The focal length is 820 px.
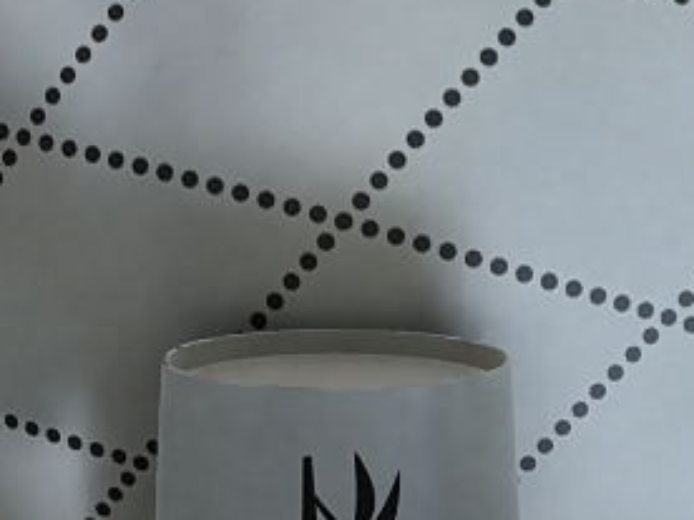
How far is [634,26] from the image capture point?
137 mm

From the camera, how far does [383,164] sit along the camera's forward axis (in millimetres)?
145

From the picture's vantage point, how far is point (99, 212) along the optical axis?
15.0 centimetres

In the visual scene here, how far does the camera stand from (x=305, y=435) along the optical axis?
97 millimetres

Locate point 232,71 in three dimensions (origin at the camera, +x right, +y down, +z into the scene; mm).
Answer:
(-21, -34, 143)

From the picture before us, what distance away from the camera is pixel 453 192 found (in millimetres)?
145

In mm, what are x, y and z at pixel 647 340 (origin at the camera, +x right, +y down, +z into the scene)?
(57, 15, 147)

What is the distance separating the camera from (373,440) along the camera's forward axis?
0.10 metres

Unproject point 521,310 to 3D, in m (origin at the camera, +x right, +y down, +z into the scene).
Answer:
(0.032, 0.009, 0.147)

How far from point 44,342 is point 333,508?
0.08m

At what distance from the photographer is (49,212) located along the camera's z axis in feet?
0.49

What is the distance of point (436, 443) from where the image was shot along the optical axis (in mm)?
99

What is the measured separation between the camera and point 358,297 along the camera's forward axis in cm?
14.9
